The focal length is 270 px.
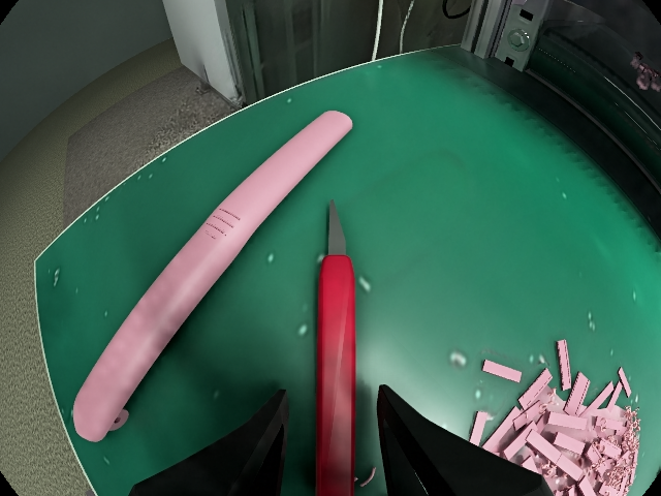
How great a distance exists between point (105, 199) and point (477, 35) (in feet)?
1.685

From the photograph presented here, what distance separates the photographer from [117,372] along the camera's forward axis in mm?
92

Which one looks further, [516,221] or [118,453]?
[516,221]

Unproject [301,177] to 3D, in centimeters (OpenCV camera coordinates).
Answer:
(-1.8, -4.3, 16.4)

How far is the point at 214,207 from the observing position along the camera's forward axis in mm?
163

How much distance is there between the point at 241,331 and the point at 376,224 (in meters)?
0.094

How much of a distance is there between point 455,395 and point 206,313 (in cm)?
13.2

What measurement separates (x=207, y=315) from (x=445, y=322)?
0.401ft

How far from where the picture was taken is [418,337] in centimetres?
12.5

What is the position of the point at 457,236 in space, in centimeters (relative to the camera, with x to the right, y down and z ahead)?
(7.6, -0.7, 15.2)

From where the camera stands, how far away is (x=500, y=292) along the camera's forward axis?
134 millimetres

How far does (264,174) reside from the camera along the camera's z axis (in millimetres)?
155

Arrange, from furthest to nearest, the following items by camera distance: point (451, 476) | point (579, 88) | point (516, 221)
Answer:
point (579, 88)
point (516, 221)
point (451, 476)

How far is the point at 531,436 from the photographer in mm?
88

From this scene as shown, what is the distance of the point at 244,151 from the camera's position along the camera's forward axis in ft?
0.615

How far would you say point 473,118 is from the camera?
0.216 meters

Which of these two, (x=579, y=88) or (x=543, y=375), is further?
(x=579, y=88)
